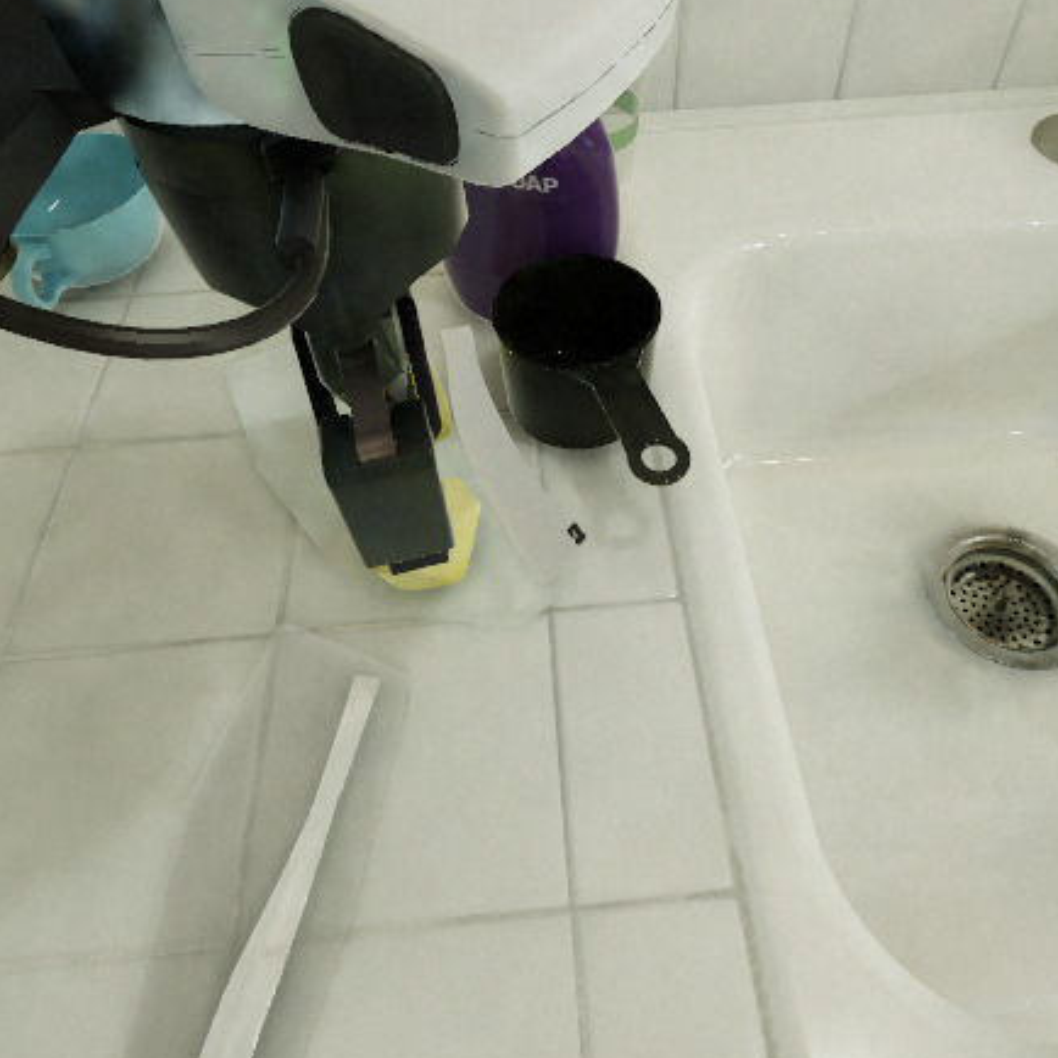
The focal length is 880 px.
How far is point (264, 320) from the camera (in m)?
0.149
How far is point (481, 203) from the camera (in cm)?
42.1
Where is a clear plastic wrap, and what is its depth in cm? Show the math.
Position in the image: (296, 732)
Endpoints: (158, 902), (338, 950)
Apparent size = sqrt((338 - 158)**2 + (950 - 902)**2) = 186 px
Real size ~ 6.4 cm
Depth = focal length * real size / apparent size = 880 * 6.4 / 186 = 30.3 cm
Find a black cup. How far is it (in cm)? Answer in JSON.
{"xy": [608, 344], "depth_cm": 45.4}
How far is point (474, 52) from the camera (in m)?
0.140
